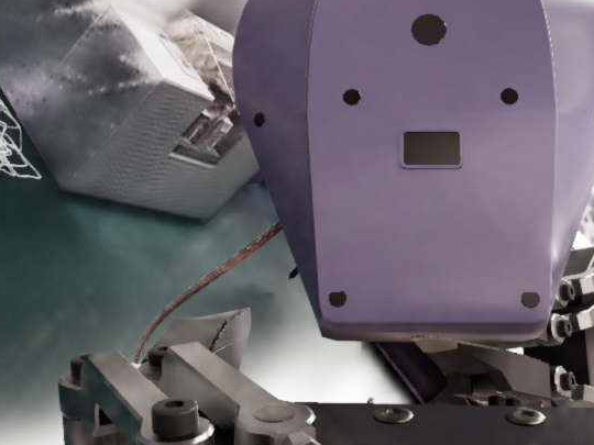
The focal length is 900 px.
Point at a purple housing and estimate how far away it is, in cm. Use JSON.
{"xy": [462, 77], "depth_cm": 24.5}
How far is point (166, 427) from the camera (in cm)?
11.4
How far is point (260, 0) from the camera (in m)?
0.27
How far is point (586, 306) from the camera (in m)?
0.30
